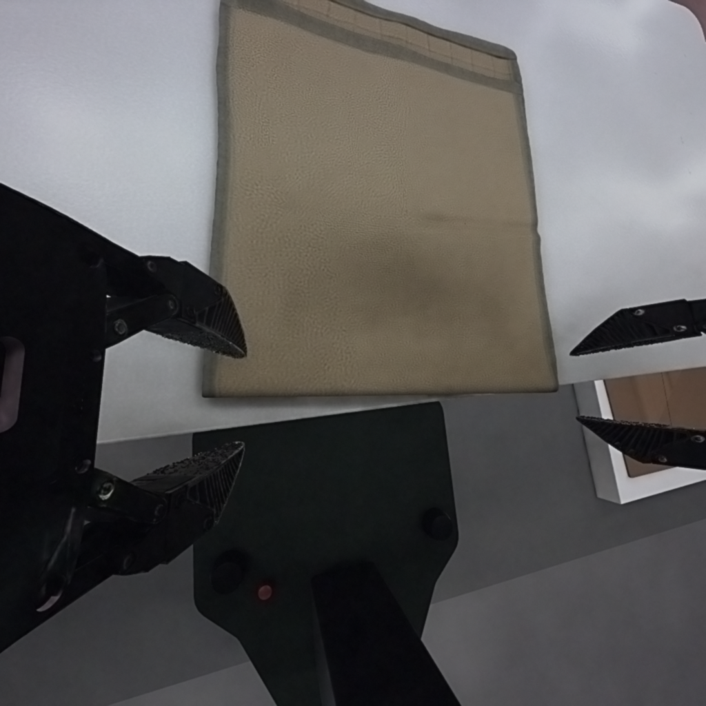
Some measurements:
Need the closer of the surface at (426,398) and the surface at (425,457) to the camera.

the surface at (426,398)

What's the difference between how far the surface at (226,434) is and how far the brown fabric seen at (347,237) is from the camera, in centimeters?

37.5 centimetres

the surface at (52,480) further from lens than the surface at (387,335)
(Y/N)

N

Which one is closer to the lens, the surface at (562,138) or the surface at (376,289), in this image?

the surface at (376,289)

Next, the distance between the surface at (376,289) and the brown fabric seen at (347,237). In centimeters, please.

5.4 centimetres

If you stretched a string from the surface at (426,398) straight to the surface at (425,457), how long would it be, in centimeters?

53.9 centimetres

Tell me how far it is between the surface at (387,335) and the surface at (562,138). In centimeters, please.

36.4 centimetres

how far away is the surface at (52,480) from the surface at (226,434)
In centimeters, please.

64.0 centimetres

